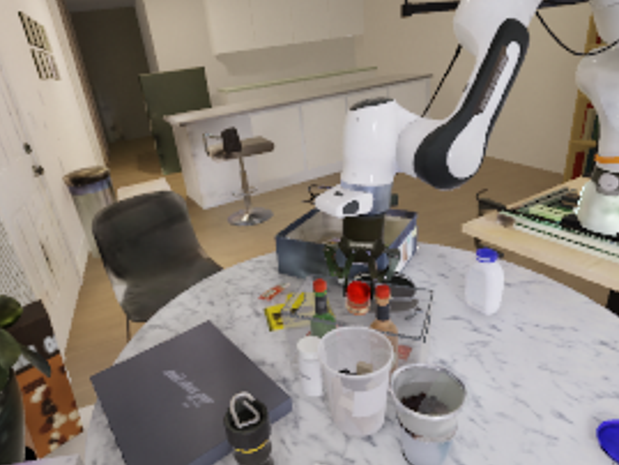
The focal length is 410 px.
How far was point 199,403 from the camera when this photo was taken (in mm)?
687

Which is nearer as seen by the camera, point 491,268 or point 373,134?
point 373,134

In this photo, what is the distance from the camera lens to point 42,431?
0.798 m

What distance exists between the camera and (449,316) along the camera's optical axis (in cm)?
91.9

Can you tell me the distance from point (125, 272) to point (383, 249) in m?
1.385

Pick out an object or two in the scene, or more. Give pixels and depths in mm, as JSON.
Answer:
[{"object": "dark grey box", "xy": [176, 380], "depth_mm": 740}, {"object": "translucent container", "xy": [357, 397], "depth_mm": 605}]

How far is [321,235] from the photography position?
4.396 feet

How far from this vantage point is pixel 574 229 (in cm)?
101.9

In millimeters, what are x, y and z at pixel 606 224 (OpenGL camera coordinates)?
(647, 16, -975)

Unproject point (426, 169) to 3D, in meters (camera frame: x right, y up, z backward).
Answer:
(0.165, 0.091, -0.617)

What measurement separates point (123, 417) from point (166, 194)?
1313 mm

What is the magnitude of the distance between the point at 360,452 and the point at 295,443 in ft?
0.329

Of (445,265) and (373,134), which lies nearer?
(373,134)

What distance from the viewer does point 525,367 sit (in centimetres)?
77.1

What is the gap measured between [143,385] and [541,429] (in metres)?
0.665

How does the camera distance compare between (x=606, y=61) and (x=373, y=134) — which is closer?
(x=373, y=134)

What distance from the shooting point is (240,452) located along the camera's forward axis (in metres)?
0.446

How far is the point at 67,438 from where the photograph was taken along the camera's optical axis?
84.6 cm
